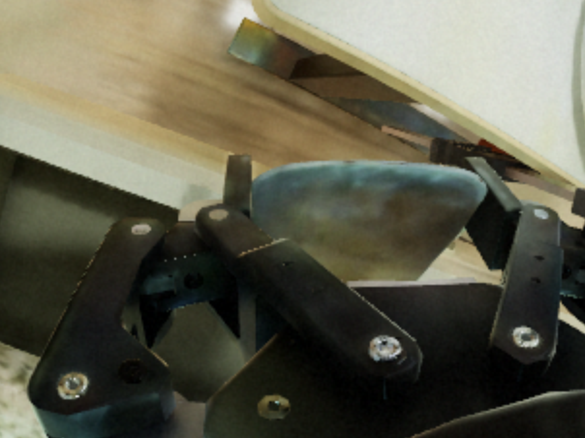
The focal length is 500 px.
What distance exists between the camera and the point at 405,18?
18.5 centimetres

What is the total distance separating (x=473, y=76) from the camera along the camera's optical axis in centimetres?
19.7

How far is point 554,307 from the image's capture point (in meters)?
0.085

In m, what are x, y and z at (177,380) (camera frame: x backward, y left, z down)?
(-0.357, 0.085, 0.122)

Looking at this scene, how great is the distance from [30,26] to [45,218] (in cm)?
80.8

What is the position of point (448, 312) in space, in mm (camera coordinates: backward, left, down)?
(-95, -31, 19)

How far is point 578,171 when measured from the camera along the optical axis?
0.726ft

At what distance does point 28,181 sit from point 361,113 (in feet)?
2.695

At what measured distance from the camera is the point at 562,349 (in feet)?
0.278

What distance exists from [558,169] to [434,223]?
101 mm

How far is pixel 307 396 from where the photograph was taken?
3.01 inches

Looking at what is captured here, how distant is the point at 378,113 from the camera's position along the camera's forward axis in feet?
3.406

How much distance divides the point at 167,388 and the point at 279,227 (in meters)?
0.092

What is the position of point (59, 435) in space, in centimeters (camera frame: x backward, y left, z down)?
(-7.0, 3.7, 3.5)

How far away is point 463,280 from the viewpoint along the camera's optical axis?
0.105 meters

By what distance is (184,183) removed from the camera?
209 millimetres

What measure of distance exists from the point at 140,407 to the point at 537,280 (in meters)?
0.078
